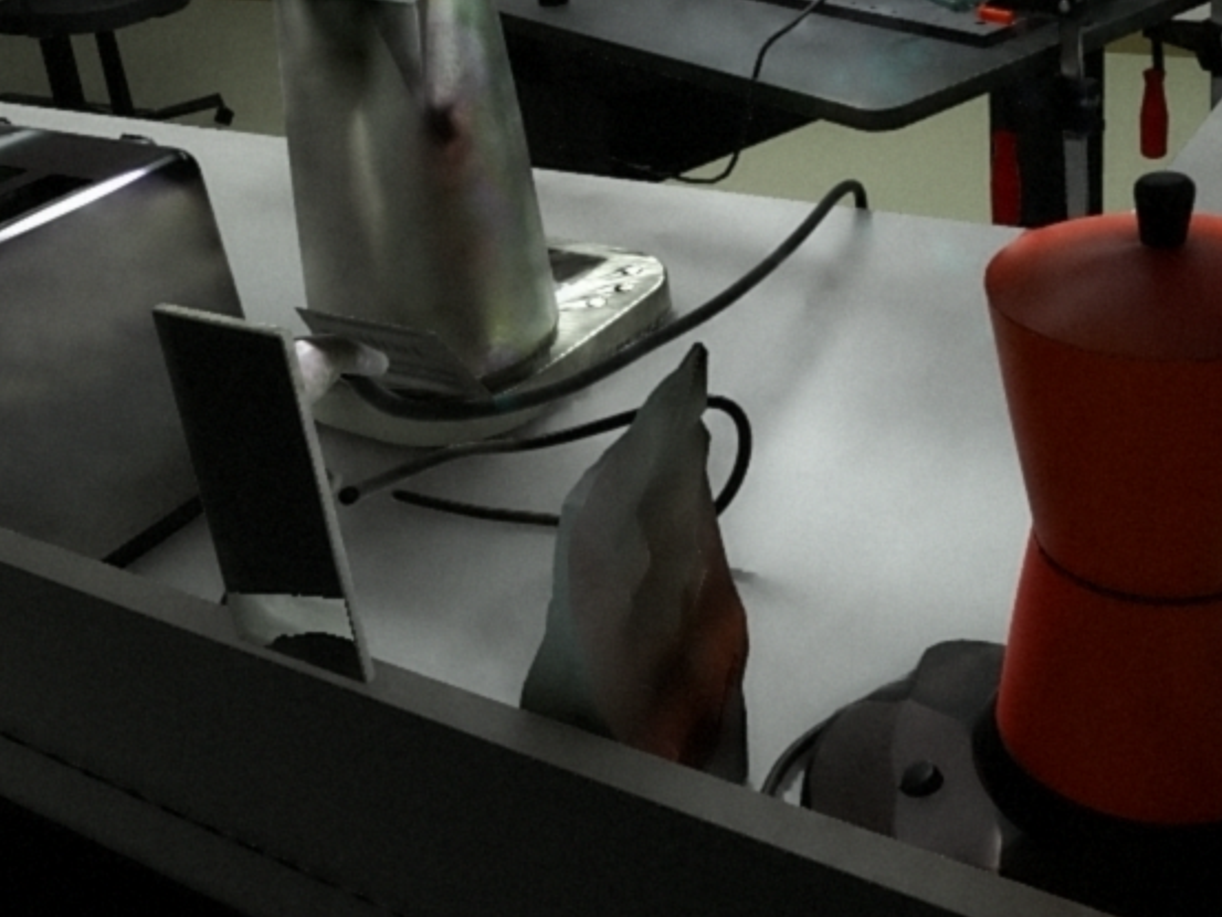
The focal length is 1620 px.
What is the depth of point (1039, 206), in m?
1.50
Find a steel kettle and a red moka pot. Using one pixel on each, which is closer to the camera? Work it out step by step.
Steel kettle: pixel (429, 166), depth: about 84.3 cm
Red moka pot: pixel (1154, 701), depth: about 49.9 cm
Comparison: 49.9 < 84.3
Closer: red moka pot
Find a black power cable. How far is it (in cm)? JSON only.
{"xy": [719, 303], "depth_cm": 86.6}
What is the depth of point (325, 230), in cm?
87.0
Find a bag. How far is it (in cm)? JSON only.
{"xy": [644, 626], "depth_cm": 53.3}
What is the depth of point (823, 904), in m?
0.45
